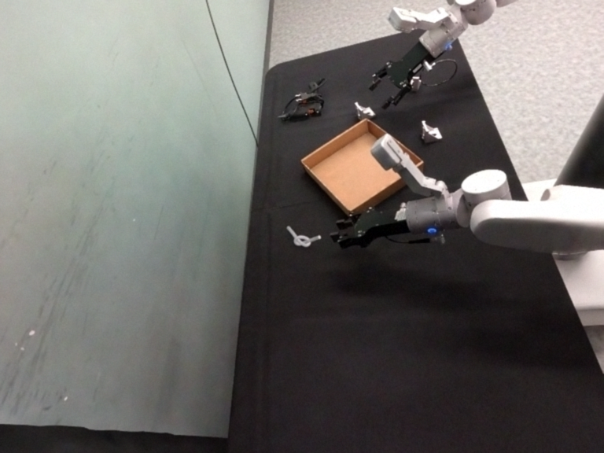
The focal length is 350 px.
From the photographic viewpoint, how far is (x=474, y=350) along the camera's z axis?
577 millimetres

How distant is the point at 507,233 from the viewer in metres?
0.461

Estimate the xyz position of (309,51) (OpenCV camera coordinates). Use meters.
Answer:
(0.054, -1.268, 2.504)

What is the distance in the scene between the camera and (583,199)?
1.429 feet

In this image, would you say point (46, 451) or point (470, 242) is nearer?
point (46, 451)

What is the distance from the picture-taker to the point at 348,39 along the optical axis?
2.470 metres

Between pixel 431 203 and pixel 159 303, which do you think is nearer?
pixel 431 203

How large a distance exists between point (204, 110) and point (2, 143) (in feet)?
2.820

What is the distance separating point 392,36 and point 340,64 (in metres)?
0.188

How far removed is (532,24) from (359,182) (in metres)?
2.122

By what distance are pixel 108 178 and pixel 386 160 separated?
633mm

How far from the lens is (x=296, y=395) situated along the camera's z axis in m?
0.597

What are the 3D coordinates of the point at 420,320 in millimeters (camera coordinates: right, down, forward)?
(213, 169, 620)

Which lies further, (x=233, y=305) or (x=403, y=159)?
(x=233, y=305)

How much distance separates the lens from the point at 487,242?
482 mm

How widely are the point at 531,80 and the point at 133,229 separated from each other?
6.847 feet

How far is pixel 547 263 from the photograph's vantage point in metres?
0.627

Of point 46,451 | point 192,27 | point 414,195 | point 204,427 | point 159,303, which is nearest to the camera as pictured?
point 46,451

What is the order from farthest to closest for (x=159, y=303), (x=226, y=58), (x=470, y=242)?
1. (x=226, y=58)
2. (x=159, y=303)
3. (x=470, y=242)

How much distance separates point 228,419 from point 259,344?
74.1 cm

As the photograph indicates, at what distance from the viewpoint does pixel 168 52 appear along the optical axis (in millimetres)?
1137

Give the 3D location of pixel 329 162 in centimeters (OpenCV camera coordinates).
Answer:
(7.0, -16.1, 86.8)

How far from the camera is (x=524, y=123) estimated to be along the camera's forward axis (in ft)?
5.635
